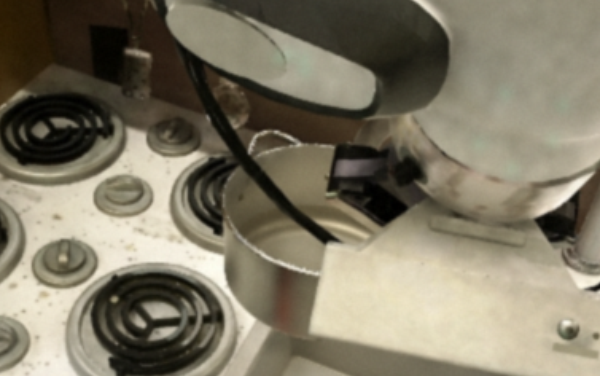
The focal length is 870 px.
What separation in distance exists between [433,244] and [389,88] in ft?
0.351

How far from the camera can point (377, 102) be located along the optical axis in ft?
0.852

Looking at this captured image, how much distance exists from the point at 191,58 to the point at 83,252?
0.409m

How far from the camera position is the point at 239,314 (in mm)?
719

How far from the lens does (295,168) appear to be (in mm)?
574

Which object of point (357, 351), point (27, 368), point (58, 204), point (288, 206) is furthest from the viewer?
point (58, 204)

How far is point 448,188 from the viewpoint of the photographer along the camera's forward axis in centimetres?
33.0

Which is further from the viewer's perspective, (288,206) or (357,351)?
(357,351)

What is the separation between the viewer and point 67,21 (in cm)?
90.8

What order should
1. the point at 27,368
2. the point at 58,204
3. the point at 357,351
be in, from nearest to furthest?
1. the point at 27,368
2. the point at 357,351
3. the point at 58,204

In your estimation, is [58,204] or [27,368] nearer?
[27,368]

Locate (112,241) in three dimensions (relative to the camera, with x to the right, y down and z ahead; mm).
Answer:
(-165, 47, 767)

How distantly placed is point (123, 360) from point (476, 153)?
1.457 feet

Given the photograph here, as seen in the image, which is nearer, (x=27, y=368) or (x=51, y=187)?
(x=27, y=368)

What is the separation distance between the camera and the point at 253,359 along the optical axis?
68.4 centimetres

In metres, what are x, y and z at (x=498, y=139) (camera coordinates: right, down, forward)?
(0.065, -0.016, 0.284)

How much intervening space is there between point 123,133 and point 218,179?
119mm

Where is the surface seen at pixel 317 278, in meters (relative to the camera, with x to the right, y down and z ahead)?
(0.009, 0.048, 0.471)

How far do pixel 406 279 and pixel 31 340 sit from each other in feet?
1.432

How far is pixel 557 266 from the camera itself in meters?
0.338

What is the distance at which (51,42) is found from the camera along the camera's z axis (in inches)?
36.89

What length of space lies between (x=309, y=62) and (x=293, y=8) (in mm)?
23

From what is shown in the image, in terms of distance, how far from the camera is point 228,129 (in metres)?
0.390
